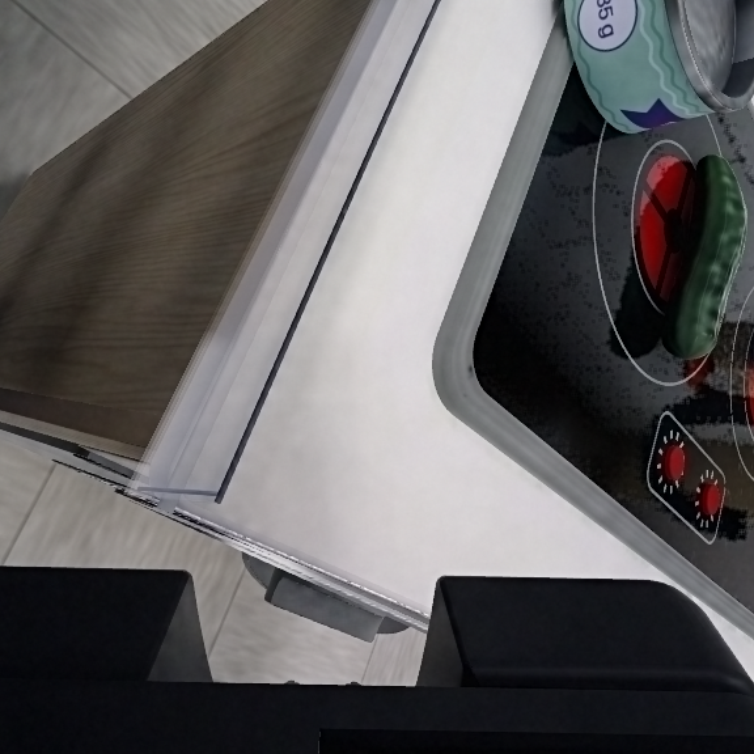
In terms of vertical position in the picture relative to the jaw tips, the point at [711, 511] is further up.
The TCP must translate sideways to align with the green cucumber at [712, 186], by 131 mm right.
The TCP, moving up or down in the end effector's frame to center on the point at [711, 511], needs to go 19 mm down.
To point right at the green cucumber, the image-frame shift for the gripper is up.
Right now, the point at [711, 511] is 176 mm from the gripper tips.
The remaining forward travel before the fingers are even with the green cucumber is 124 mm.
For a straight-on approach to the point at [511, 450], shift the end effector 48 mm right and 41 mm up.
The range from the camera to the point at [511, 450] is 171 mm.
